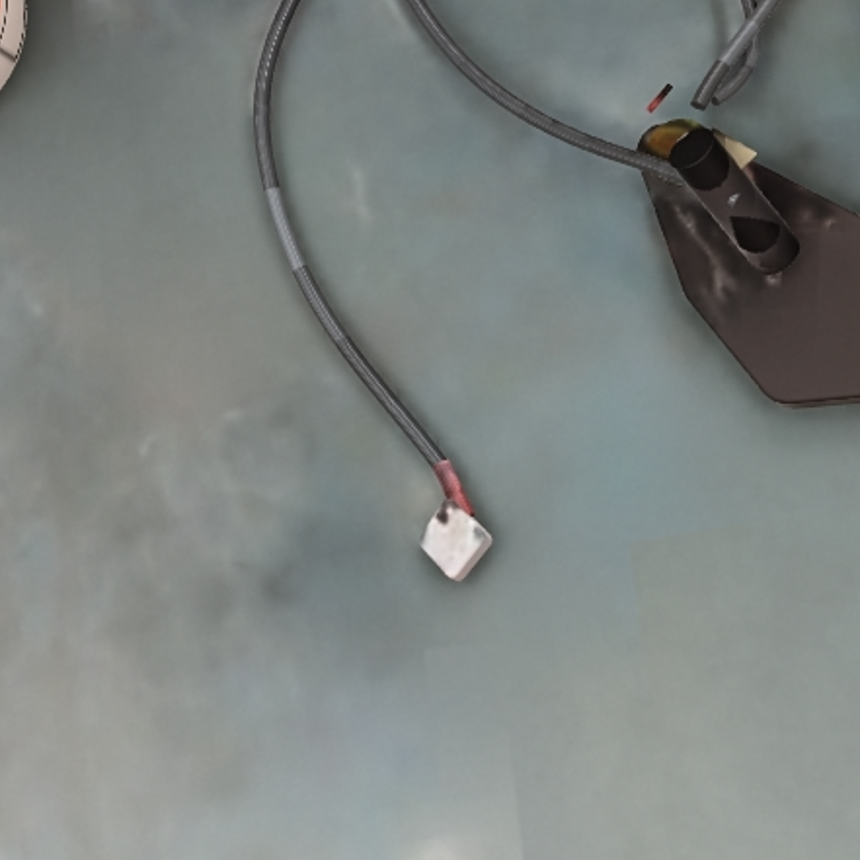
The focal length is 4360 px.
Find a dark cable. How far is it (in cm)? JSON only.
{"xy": [266, 67], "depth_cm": 192.7}
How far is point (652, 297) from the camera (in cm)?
186.3
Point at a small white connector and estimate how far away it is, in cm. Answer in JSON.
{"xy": [447, 529], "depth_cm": 186.4}
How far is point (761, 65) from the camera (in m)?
1.861
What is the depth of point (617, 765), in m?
1.841
